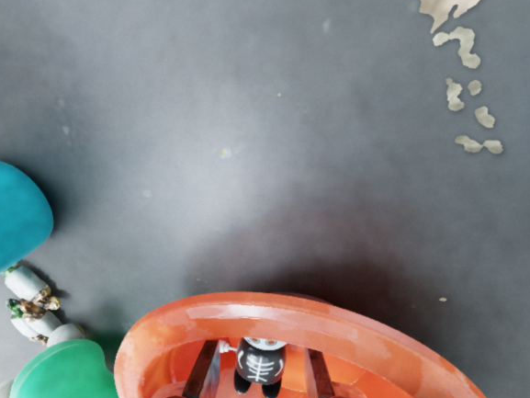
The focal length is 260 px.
side shift to align with the candy near (33,314) = Left 177 millimeters.
side shift to align with the point at (40,153) = Left 127 millimeters.
side shift to align with the point at (415,330) = Right 83 millimeters.
the point at (40,153) vertical offset from gripper line, tool frame = Up 106 millimeters.
TCP to the candy near (33,314) along tool axis = 66 millimeters.
